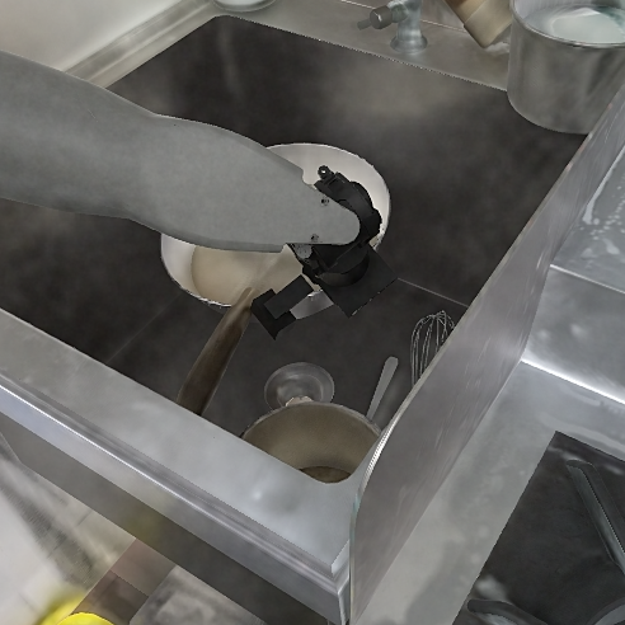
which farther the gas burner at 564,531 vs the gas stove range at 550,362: The gas stove range.
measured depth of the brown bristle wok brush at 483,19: 824 millimeters.
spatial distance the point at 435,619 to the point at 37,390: 332 millimeters.
